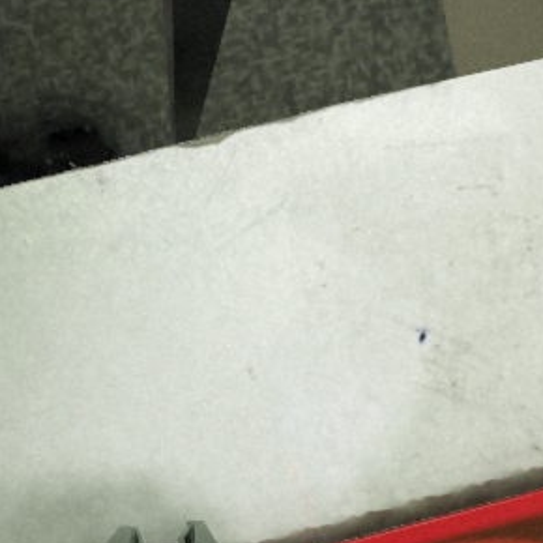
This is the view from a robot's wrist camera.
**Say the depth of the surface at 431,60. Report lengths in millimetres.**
1402

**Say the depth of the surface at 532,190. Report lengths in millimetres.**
174

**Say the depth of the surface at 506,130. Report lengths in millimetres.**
168

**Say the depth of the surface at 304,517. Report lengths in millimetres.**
173

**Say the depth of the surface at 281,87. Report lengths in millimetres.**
1296

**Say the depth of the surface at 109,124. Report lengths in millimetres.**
1176

